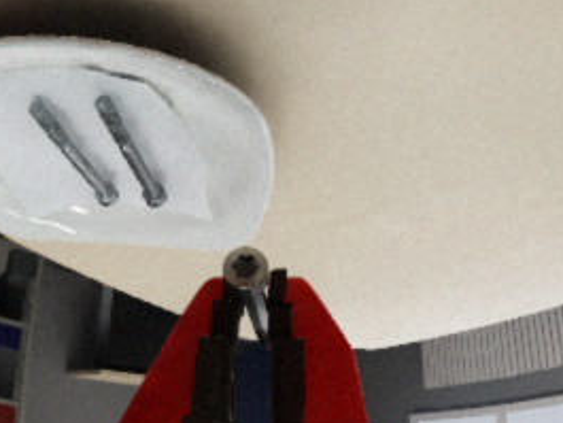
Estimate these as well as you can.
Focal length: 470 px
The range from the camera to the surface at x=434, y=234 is 296 mm.
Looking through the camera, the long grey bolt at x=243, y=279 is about 99 mm away.
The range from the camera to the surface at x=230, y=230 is 212 mm.
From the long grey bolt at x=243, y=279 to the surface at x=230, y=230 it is 114 mm.
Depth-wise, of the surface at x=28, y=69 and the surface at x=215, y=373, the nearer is the surface at x=215, y=373.
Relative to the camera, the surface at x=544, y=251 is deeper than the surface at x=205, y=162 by 160 mm.
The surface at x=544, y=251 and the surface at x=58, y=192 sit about 349 mm from each other.
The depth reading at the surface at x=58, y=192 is 205 mm.
